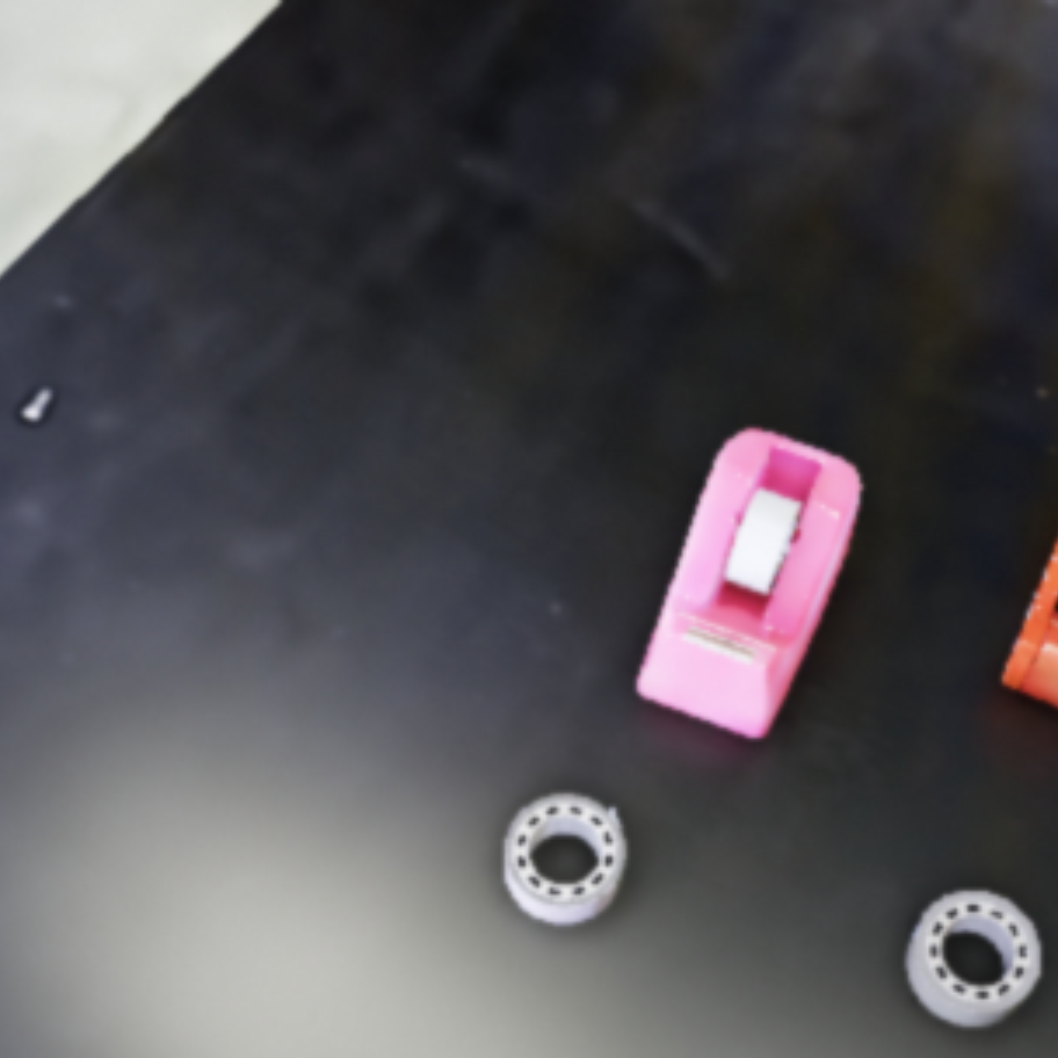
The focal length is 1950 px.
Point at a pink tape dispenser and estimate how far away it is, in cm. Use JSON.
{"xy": [749, 635], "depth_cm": 68.7}
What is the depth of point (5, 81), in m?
1.796
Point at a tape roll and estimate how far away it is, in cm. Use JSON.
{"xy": [958, 906], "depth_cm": 65.9}
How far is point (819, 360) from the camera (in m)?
0.780
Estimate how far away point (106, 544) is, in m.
0.720
